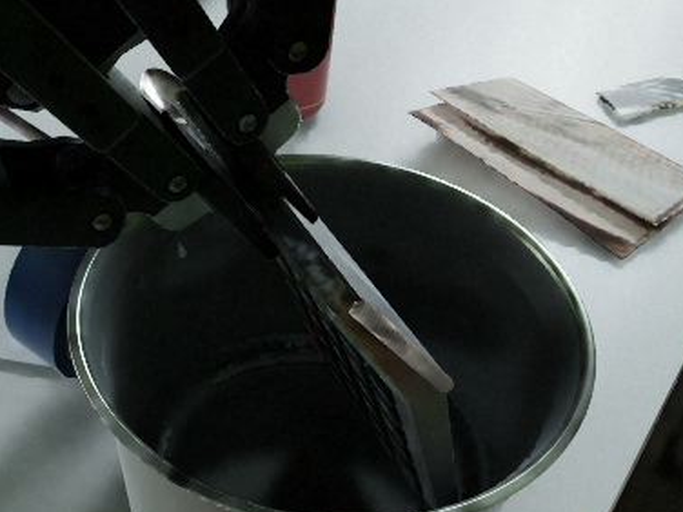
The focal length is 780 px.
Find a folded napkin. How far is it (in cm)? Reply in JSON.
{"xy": [585, 180], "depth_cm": 48.6}
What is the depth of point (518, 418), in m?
0.300
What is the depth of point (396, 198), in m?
0.318
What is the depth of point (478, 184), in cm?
50.0
